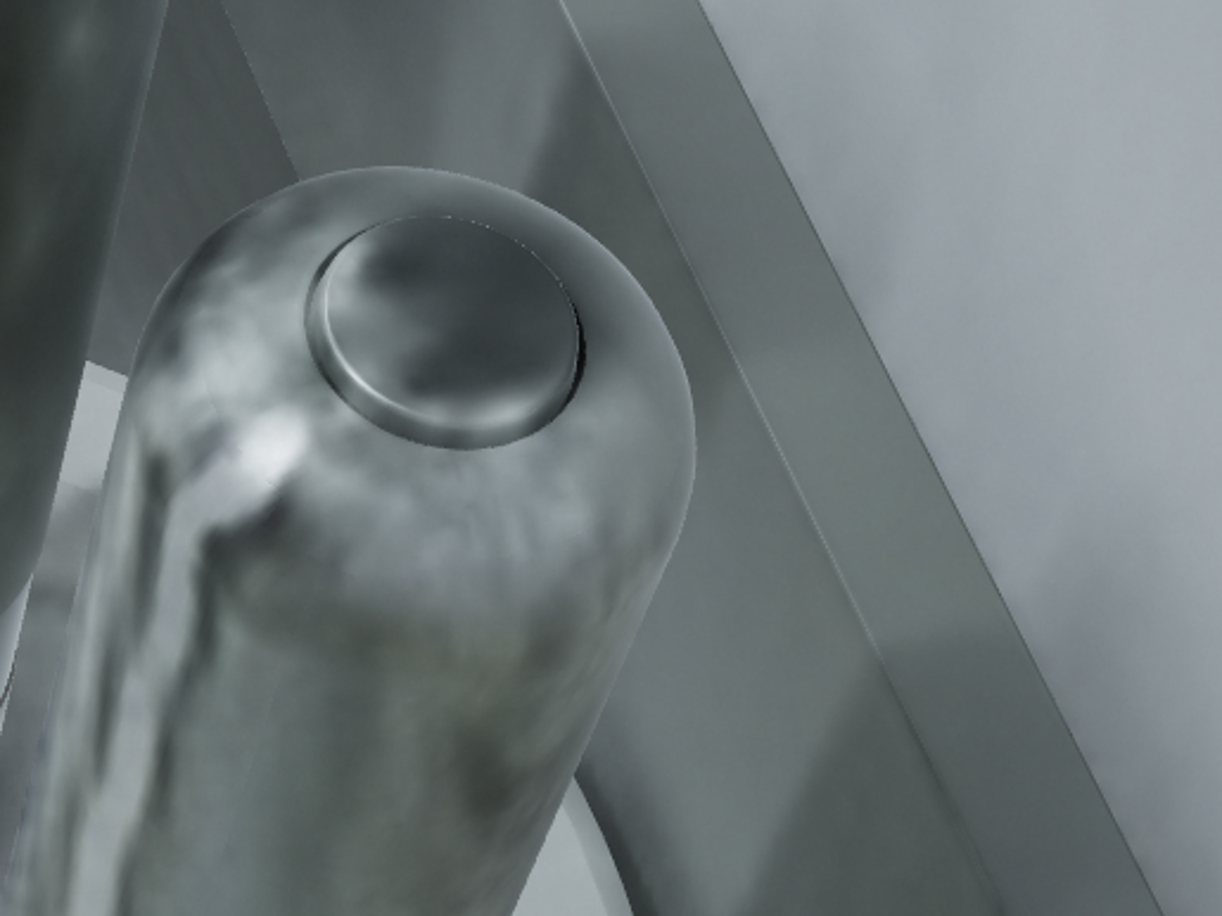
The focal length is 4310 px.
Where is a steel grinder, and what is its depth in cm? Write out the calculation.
Location: (300, 689)
Edges: (93, 522), (625, 653)
Size in the image = sqrt((625 - 93)**2 + (653 - 522)**2) = 548 px
Real size ~ 4.8 cm
Distance from the camera = focal length * real size / size in the image = 4310 * 4.8 / 548 = 37.8 cm
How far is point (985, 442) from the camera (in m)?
0.508
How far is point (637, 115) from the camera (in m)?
0.542
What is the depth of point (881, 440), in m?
0.520
